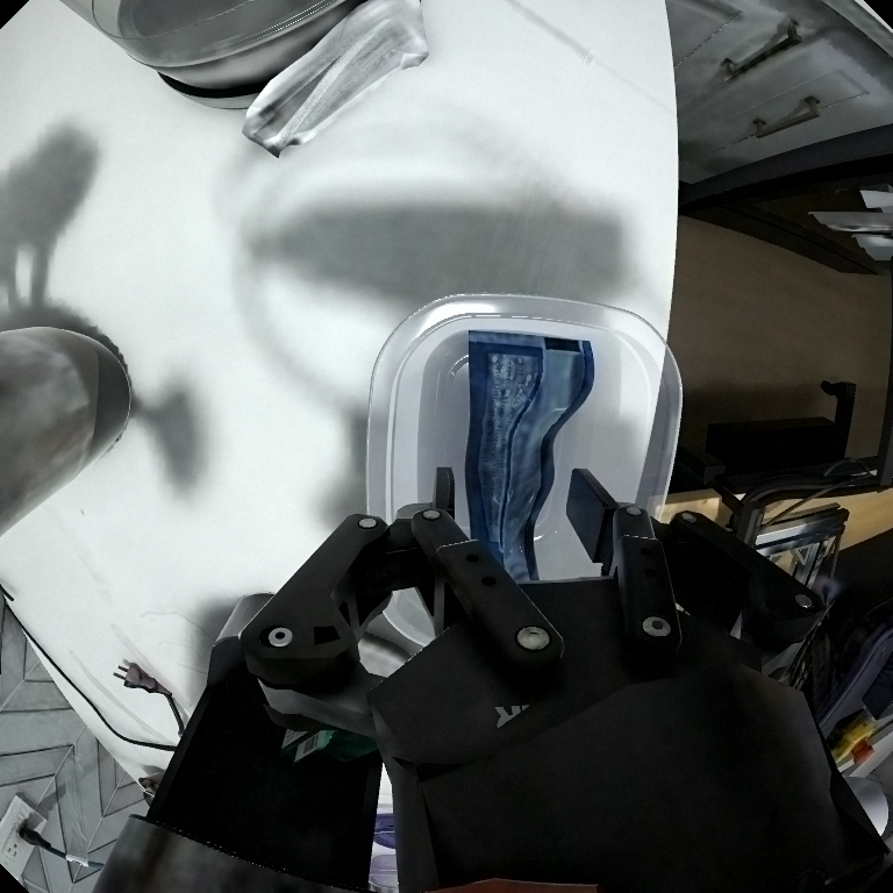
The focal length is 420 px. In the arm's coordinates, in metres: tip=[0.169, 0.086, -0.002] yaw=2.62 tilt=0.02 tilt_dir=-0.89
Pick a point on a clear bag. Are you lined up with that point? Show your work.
Clear bag: pixel (293, 109)
Where the gripper would land: (504, 469)
Offset right in the picture ≈ -0.100 m
Offset up in the picture ≈ 0.170 m
Picture right, in the arm's axes = (cos(yaw), sin(yaw)) = (cos(2.62), sin(2.62)) = (-0.867, 0.498)
Picture up, in the arm's axes = (-sin(yaw), cos(yaw)) = (-0.498, -0.867)
Move = offset right · picture right + offset up · picture up = -0.100 · (-0.867, 0.498) + 0.170 · (-0.498, -0.867) = (0.002, -0.197) m
Target = tip + move = (0.169, 0.086) + (0.002, -0.197) = (0.171, -0.111) m
Length of the move = √(0.002² + (-0.197)²) = 0.197 m
Lined up (within 0.02 m)? 0.197 ≥ 0.02, so no
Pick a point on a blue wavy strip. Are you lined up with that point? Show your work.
Blue wavy strip: pixel (521, 462)
Where the gripper would land: (504, 469)
Offset right in the picture ≈ 0.006 m
Offset up in the picture ≈ 0.005 m
Picture right, in the arm's axes = (cos(yaw), sin(yaw)) = (cos(2.62), sin(2.62)) = (-0.867, 0.498)
Picture up, in the arm's axes = (-sin(yaw), cos(yaw)) = (-0.498, -0.867)
Move = offset right · picture right + offset up · picture up = 0.006 · (-0.867, 0.498) + 0.005 · (-0.498, -0.867) = (-0.008, -0.001) m
Target = tip + move = (0.169, 0.086) + (-0.008, -0.001) = (0.161, 0.085) m
Length of the move = √((-0.008)² + (-0.001)²) = 0.008 m
Lined up (within 0.02 m)? 0.008 < 0.02, so yes
